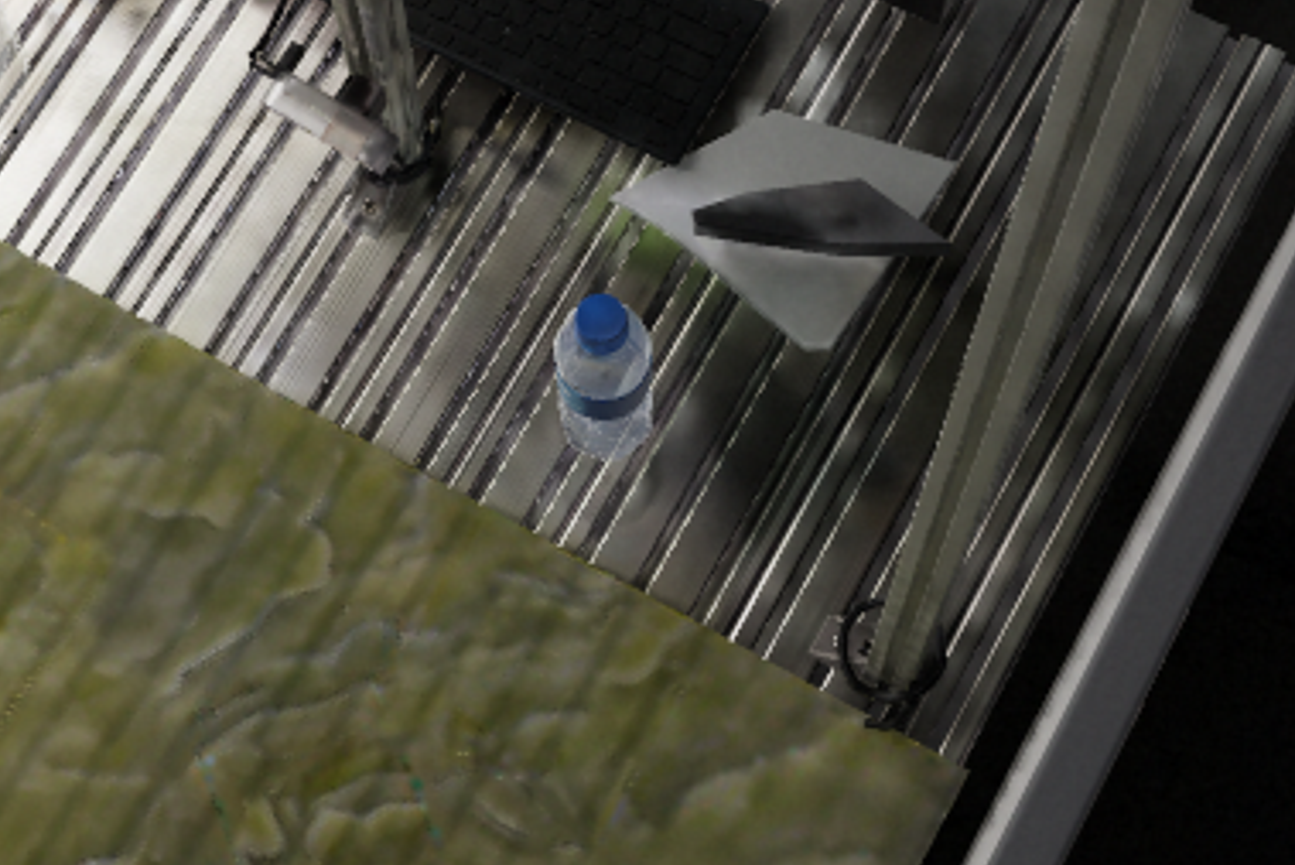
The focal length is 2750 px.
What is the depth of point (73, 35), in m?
1.909
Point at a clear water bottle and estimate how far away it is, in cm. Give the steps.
Location: (613, 384)
Edges: (557, 384), (648, 384)
Size in the image = 648 - 557 = 91 px
True size ~ 5.4 cm
Depth = focal length * true size / size in the image = 2750 * 5.4 / 91 = 163.2 cm
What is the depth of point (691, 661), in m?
1.705
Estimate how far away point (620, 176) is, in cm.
183.4
